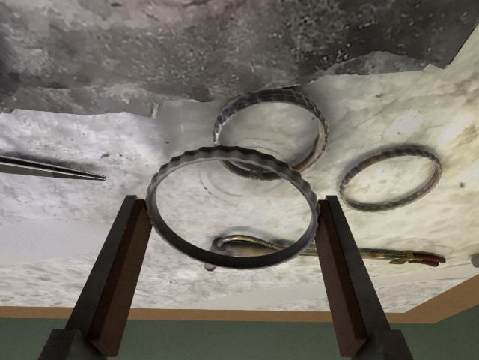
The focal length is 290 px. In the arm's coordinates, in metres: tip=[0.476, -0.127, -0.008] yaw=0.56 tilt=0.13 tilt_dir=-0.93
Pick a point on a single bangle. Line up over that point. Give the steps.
Single bangle: pixel (436, 160)
Where the gripper would land: (232, 116)
Gap right in the picture: about 0.126 m
Gap up in the picture: about -0.040 m
Picture right, in the arm's axes = (cos(yaw), sin(yaw)) = (cos(0.56), sin(0.56)) = (0.847, 0.531)
Picture up, in the arm's axes = (-sin(yaw), cos(yaw)) = (-0.531, 0.847)
Move = gap right * picture right + gap up * picture up = 0.126 * (0.847, 0.531) + (-0.040) * (-0.531, 0.847) = (0.128, 0.033) m
Target = tip + move = (0.476, -0.127) + (0.128, 0.033) = (0.604, -0.094) m
Length of the move = sqrt(0.128^2 + 0.033^2) = 0.132 m
Lined up before moving (within 0.02 m)? 0.132 >= 0.02, so no
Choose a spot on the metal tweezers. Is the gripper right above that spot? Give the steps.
Metal tweezers: pixel (18, 169)
Where the gripper would land: (232, 116)
Gap right in the picture: about -0.131 m
Gap up in the picture: about -0.042 m
Picture right, in the arm's axes = (cos(yaw), sin(yaw)) = (cos(0.56), sin(0.56)) = (0.847, 0.531)
Picture up, in the arm's axes = (-sin(yaw), cos(yaw)) = (-0.531, 0.847)
Move = gap right * picture right + gap up * picture up = -0.131 * (0.847, 0.531) + (-0.042) * (-0.531, 0.847) = (-0.089, -0.105) m
Target = tip + move = (0.476, -0.127) + (-0.089, -0.105) = (0.387, -0.232) m
Length of the move = sqrt((-0.089)^2 + (-0.105)^2) = 0.138 m
Lined up (within 0.02 m)? 0.138 >= 0.02, so no
